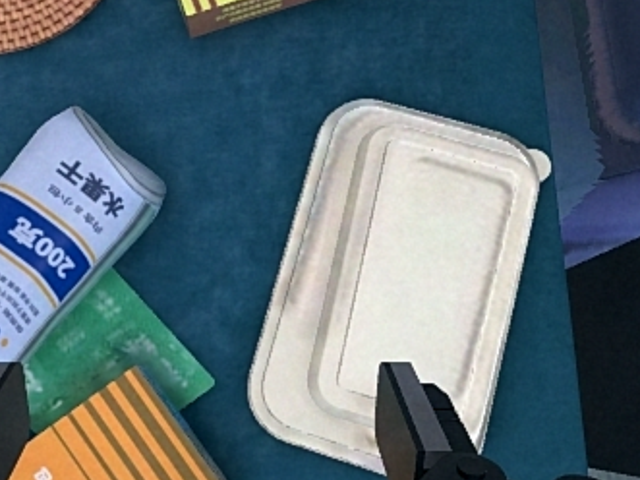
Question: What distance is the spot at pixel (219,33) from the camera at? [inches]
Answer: Roughly 15.7 inches

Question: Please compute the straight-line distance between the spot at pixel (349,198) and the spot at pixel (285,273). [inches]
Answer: Roughly 2.0 inches

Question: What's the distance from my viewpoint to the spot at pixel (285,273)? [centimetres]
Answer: Roughly 35.9 centimetres

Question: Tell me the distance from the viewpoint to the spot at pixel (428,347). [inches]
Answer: Roughly 13.3 inches

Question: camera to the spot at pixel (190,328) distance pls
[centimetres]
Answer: Roughly 35.7 centimetres

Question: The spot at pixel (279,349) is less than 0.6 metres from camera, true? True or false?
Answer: True

